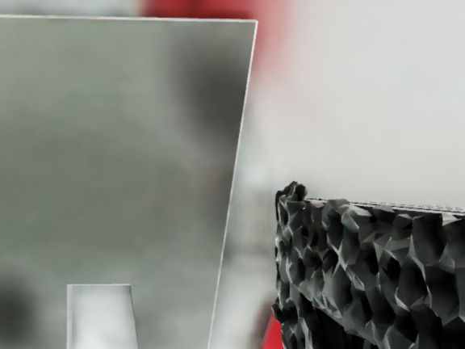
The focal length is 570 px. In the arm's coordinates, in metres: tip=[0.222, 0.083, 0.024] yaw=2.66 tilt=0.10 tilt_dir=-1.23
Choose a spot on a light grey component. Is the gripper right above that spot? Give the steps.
Light grey component: at (30, 146)
Spot straight below the gripper: (82, 226)
Gap right in the image ≈ -0.008 m
Gap up in the image ≈ 0.014 m
Image right, in the arm's axes = (cos(yaw), sin(yaw)) = (cos(2.66), sin(2.66)) = (-0.886, 0.463)
Image up, in the arm's axes = (-sin(yaw), cos(yaw)) = (-0.463, -0.886)
Move = gap right × image right + gap up × image up = -0.008 × (-0.886, 0.463) + 0.014 × (-0.463, -0.886) = (0.001, -0.016) m
Target = tip + move = (0.222, 0.083) + (0.001, -0.016) = (0.223, 0.067) m
Length of the move = √(0.001² + (-0.016)²) = 0.016 m
Lined up (within 0.02 m)? 0.016 < 0.02, so yes
